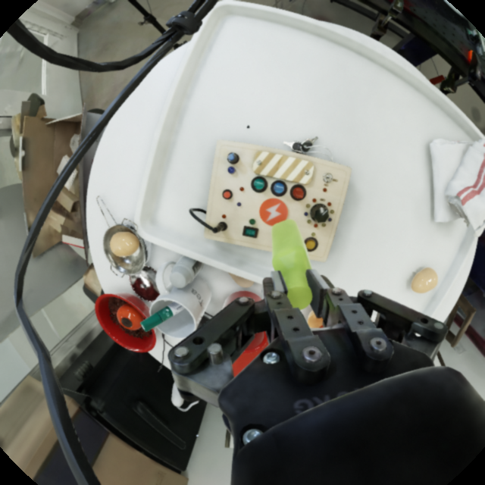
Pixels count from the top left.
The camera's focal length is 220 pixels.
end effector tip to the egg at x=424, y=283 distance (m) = 0.332
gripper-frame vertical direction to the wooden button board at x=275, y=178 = up
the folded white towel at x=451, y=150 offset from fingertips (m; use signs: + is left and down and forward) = (-0.315, -0.166, 0.117)
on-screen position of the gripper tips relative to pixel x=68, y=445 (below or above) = above
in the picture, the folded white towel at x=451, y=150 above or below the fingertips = above
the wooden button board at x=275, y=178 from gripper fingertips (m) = 0.174
